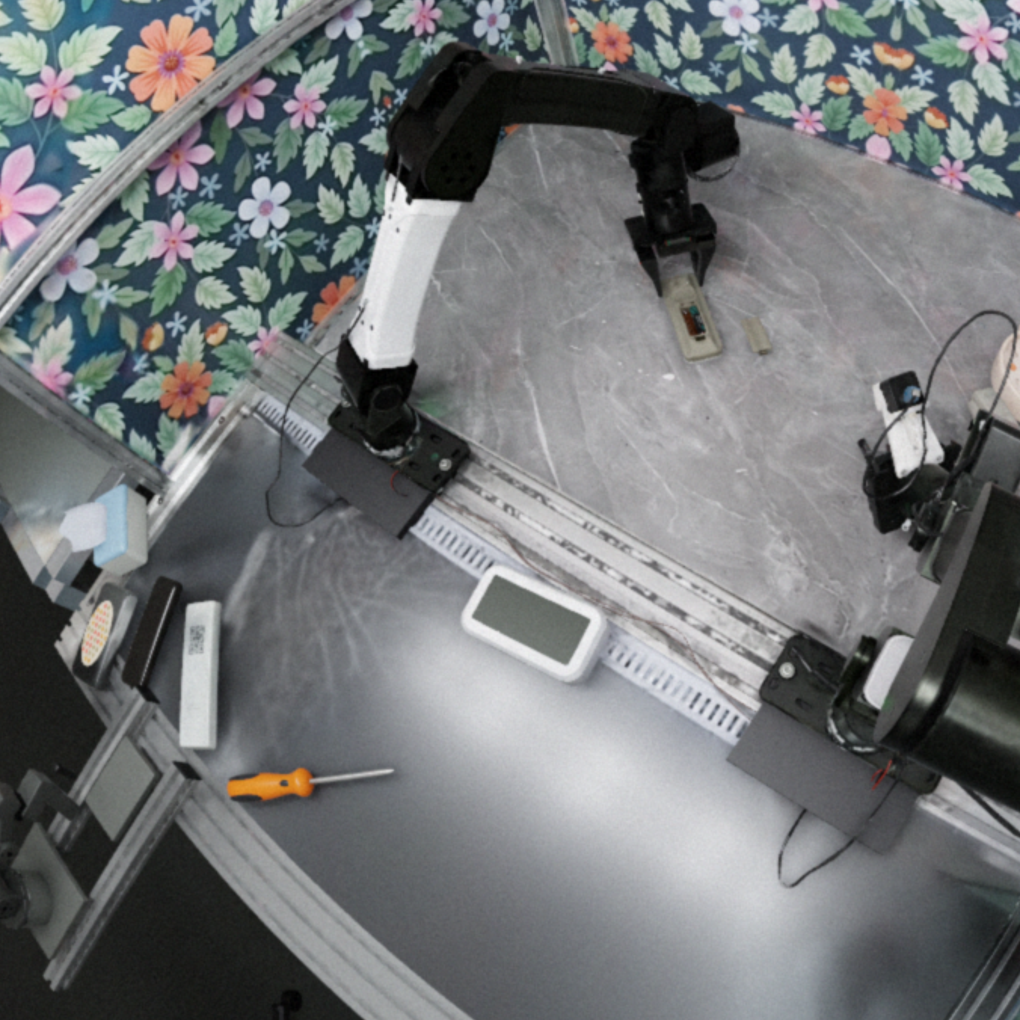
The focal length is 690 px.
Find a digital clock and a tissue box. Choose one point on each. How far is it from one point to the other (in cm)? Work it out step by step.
Digital clock: pixel (506, 622), depth: about 65.6 cm
Tissue box: pixel (118, 521), depth: about 80.9 cm
Difference in the image plane: about 56.2 cm
Depth difference = 80.9 - 65.6 = 15.3 cm
Total distance = sqrt(difference in the image plane^2 + depth difference^2) = sqrt(56.2^2 + 15.3^2) = 58.2 cm
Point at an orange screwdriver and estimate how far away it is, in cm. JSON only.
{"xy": [284, 783], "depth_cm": 64.4}
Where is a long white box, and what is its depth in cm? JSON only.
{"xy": [195, 670], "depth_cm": 73.4}
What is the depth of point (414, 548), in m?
0.764
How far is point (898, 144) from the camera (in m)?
0.871
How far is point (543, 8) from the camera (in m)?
1.007
